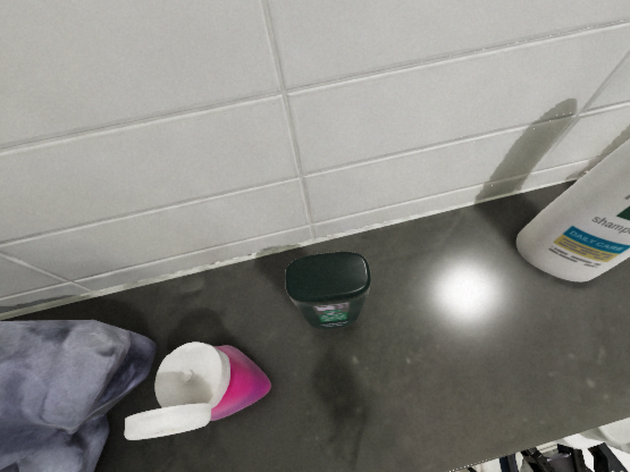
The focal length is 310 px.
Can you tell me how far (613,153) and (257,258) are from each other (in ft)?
0.98

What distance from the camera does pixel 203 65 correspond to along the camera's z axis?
0.14 meters

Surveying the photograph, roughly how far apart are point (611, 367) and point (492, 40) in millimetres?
275

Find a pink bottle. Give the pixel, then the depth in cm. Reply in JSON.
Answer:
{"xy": [213, 381], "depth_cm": 18.3}

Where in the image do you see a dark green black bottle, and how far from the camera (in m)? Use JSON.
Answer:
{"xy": [327, 277], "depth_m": 0.165}

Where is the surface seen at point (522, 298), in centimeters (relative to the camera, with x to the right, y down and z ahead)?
(19.3, 5.7, 27.9)

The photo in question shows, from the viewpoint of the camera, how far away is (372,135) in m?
0.21

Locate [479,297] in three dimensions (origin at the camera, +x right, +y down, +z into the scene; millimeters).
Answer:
(154, 57, 283)

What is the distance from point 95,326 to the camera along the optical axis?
0.23 meters

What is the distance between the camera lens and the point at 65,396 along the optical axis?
19.9 centimetres

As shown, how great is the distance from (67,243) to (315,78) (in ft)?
0.73

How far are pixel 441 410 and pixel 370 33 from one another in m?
0.27

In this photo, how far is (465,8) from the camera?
14.3 centimetres

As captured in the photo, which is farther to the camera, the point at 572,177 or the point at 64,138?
the point at 572,177

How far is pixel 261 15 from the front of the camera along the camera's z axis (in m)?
0.13

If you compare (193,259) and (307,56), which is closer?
(307,56)

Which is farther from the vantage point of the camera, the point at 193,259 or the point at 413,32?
the point at 193,259

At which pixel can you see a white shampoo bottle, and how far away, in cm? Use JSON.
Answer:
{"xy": [629, 195], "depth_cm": 19.1}

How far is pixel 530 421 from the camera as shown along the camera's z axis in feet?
0.78

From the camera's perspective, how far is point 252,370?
9.39 inches
